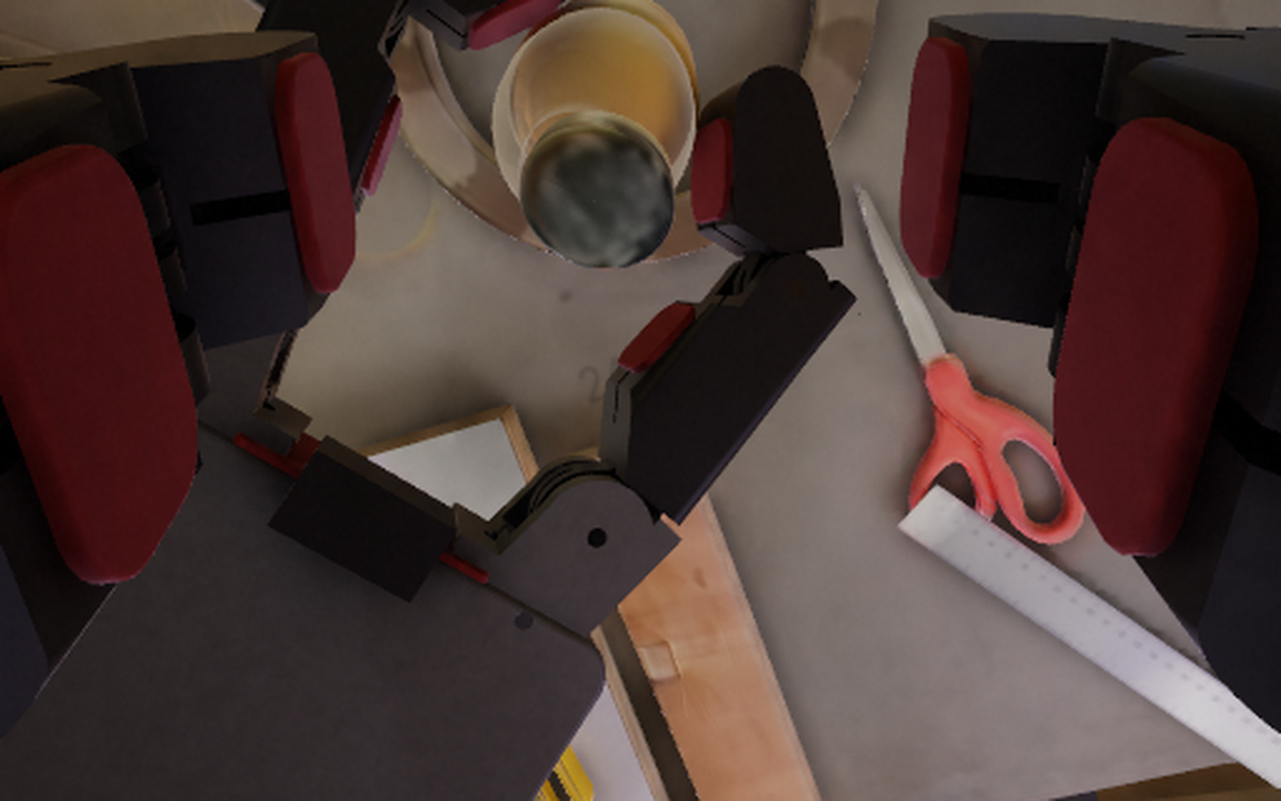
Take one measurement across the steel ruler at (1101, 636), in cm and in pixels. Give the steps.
Physical span ≈ 2.9 cm
Endpoints: (1087, 657), (1120, 611)
Span in pixels = √((1120 - 1087)² + (657 - 611)²) = 57 px
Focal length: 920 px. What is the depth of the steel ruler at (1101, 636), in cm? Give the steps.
Depth = focal length × physical span / span in pixels = 920 × 2.9 / 57 = 46.8 cm
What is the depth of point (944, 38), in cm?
13.8
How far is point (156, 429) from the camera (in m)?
0.08
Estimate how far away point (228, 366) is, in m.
0.24
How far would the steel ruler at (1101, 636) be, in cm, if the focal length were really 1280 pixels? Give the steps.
Depth = focal length × physical span / span in pixels = 1280 × 2.9 / 57 = 65.1 cm
